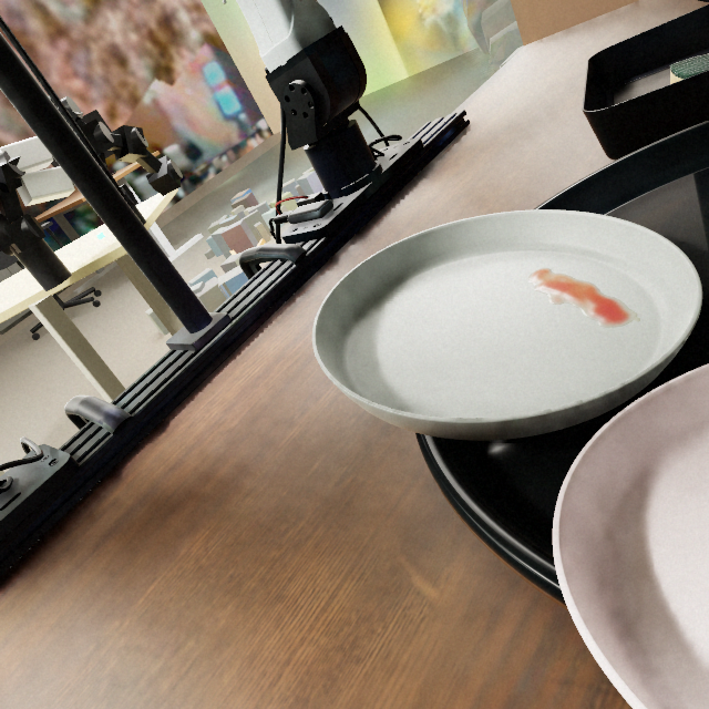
Input: What's the distance from my viewpoint to the pale grey plate seen at [550, 340]?
Output: 0.278m
Input: How big is the depth gap between point [342, 156] and point [235, 402]?
Output: 0.173m
Input: So is point [554, 542] further from the camera than 0.07m, would you say? Answer yes or no.
Output: yes
Input: I'd like to know the distance between point [342, 156] and the pale grey plate seen at [550, 340].
Output: 0.384m
Input: need distance point [235, 402] to point [509, 478]
Output: 0.234m
Input: How much is the distance from point [582, 383] to point [126, 208]?
Output: 0.364m
Input: closest to cam between point [582, 383] and point [126, 208]?
Output: point [582, 383]
Input: In terms of distance to the camera, which is greater: point [509, 478] or point [415, 134]?
Output: point [415, 134]
